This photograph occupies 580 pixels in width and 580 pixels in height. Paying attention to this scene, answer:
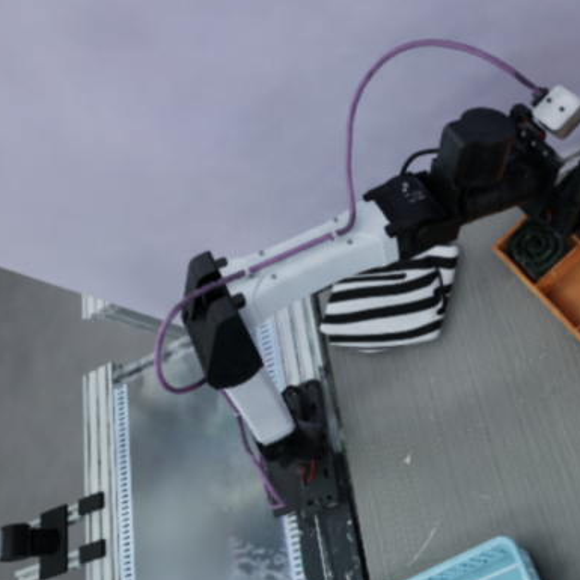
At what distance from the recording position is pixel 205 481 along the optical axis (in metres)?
1.17

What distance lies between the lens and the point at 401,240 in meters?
0.68

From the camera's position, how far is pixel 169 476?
1223 mm

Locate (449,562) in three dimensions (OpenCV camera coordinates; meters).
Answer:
(0.194, 0.332, 0.764)

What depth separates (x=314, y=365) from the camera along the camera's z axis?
1.10 m

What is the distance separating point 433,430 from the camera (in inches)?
36.28

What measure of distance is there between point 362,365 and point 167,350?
466 mm

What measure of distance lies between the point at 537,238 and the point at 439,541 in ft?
1.43

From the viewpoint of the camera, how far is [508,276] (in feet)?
3.02

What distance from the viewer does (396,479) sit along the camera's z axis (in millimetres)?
934

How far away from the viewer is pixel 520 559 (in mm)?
713

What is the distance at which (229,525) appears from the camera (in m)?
1.10

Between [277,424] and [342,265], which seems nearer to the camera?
[342,265]

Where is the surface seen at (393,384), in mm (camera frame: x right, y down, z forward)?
(161, 147, 985)

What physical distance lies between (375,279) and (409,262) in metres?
0.06

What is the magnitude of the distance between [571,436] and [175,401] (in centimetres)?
74.8

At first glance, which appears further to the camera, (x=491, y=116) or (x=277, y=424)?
(x=277, y=424)

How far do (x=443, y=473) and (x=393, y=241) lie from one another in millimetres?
394

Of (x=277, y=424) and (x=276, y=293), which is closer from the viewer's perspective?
(x=276, y=293)

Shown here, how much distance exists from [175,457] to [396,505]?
47.5 centimetres

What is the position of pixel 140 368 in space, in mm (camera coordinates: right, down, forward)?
(-301, 163, 1385)
